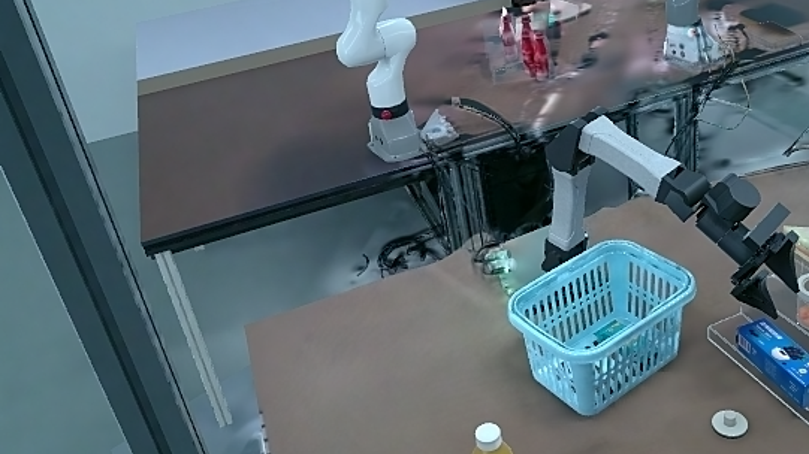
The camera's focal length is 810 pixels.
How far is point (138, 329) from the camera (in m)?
0.446
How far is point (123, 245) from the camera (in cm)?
44.6
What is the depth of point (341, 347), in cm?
173.0
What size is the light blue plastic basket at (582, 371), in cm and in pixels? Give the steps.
Actual span: about 35.5 cm
Opposite edges: (532, 368), (683, 268)
Span in the image = sqrt((683 - 532)^2 + (368 - 268)^2) = 181 px
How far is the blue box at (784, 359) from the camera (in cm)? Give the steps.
Actual span: about 7.7 cm
Opposite edges: (768, 377), (798, 346)
Span in the image = sqrt((798 - 768)^2 + (377 - 346)^2) = 43 px
Depth = focal length * actual span / span in the image = 810 * 7.7 / 43 = 145.0 cm
